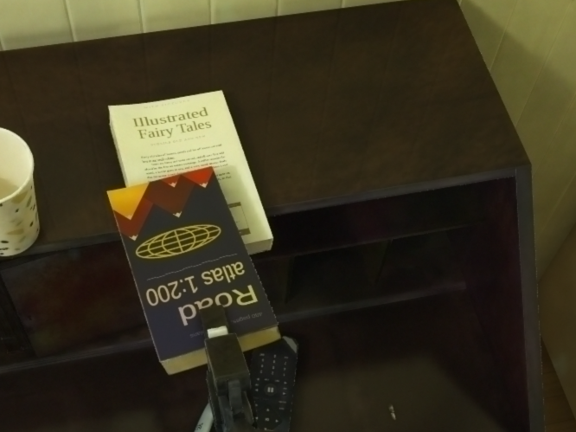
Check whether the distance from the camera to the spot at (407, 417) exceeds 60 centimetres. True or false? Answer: True
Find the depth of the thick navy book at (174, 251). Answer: ~81.7 centimetres
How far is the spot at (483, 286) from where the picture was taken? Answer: ~111.4 centimetres
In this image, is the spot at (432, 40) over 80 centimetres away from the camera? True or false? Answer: True
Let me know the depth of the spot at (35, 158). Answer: ~93.3 centimetres
